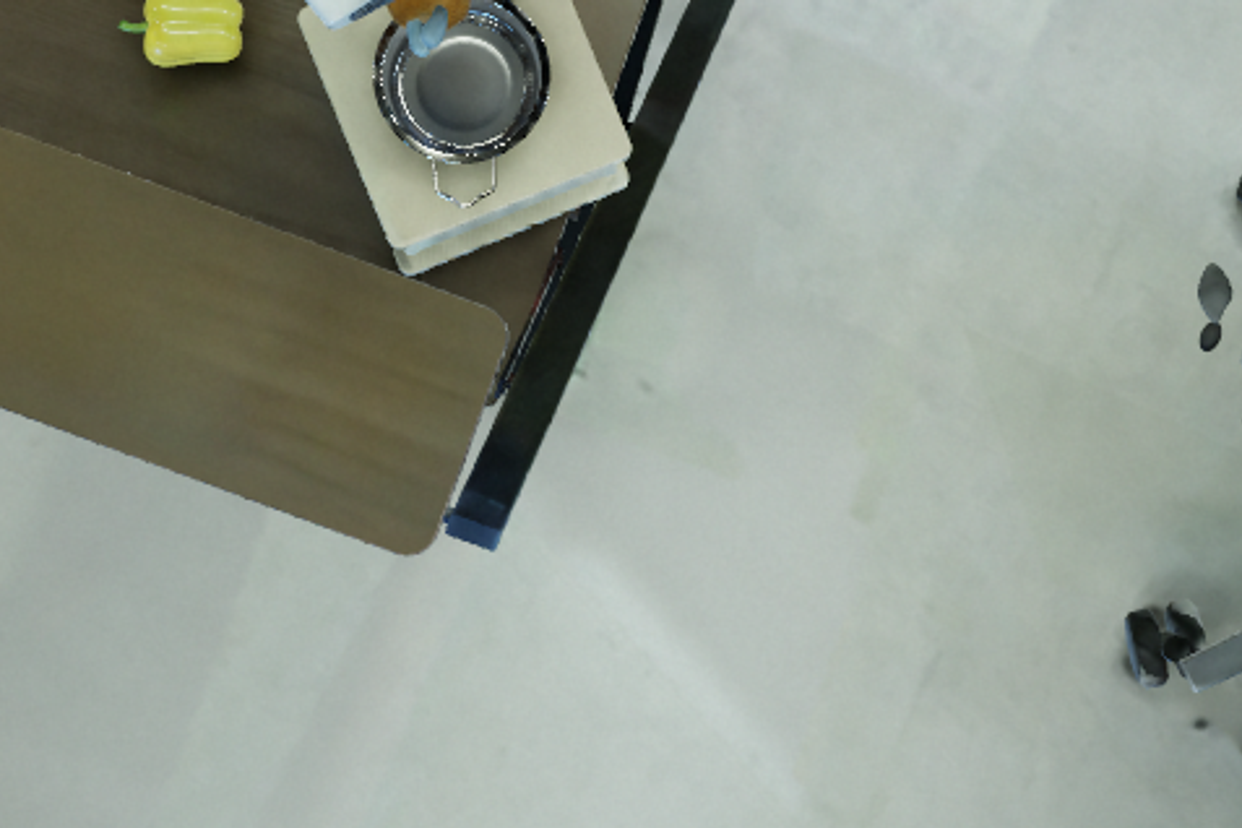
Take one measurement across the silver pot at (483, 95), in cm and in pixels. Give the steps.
True size ≈ 9.8 cm
Opposite edges: (399, 137), (541, 35)
Size in the image = √((541 - 399)² + (137 - 35)²) = 175 px
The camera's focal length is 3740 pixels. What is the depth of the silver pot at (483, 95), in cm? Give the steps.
Distance = focal length × true size / size in the image = 3740 × 9.8 / 175 = 209.4 cm
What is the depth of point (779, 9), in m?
2.94
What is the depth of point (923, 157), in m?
2.94
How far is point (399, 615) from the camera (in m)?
2.92
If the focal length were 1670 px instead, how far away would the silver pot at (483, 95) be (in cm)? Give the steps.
Distance = focal length × true size / size in the image = 1670 × 9.8 / 175 = 93.5 cm
